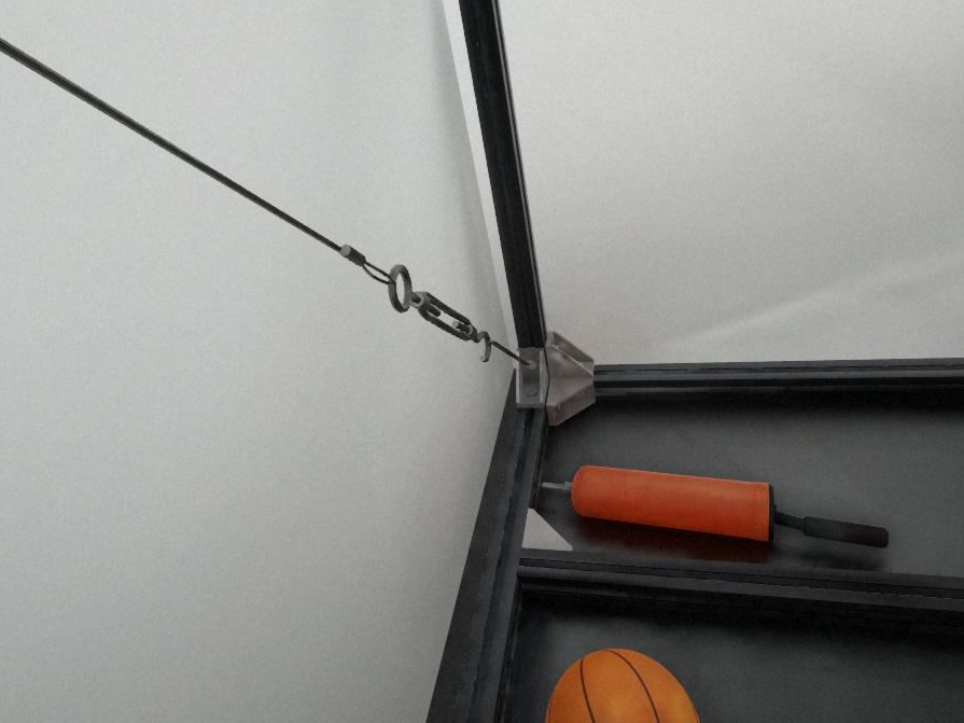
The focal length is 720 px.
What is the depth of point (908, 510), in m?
0.402
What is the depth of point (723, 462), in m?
0.459
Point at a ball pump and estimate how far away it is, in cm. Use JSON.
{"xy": [662, 490], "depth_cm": 41.6}
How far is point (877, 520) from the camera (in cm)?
40.1
